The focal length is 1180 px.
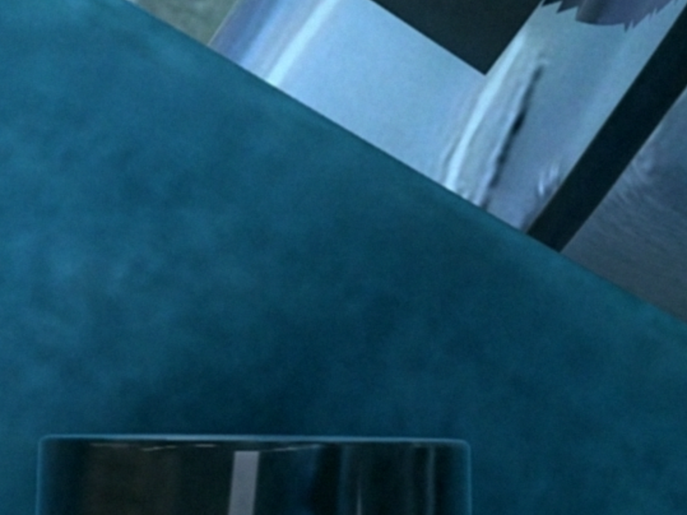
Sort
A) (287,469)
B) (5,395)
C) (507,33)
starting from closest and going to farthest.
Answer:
1. (287,469)
2. (5,395)
3. (507,33)

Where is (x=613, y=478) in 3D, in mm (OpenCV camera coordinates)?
(48, 40, 217)

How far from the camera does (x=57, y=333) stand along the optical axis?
0.21m

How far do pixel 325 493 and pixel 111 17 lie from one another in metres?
0.11

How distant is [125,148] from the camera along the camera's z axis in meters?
0.22

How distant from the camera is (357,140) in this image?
221 mm

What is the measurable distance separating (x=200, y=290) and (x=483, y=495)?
2.46 inches

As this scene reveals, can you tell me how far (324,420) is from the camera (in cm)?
21.4

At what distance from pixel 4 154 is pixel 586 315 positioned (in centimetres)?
11.1

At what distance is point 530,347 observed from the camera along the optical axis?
219 millimetres

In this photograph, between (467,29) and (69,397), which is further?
(467,29)

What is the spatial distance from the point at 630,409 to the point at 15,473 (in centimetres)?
11.1

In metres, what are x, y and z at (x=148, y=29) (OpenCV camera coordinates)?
(-0.037, -0.043, 0.220)

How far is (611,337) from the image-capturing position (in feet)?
0.72

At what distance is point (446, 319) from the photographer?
21.8 centimetres

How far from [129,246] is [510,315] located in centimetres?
7.1

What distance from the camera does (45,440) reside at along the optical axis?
0.17 metres

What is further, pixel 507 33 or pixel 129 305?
pixel 507 33

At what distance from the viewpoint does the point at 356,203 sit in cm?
21.9

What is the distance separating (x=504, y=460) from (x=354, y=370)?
0.03 m

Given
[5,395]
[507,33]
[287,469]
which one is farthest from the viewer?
[507,33]

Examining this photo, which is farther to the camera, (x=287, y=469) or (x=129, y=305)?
(x=129, y=305)

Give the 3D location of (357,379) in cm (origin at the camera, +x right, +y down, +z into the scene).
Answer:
(0.2, 2.2, 21.5)
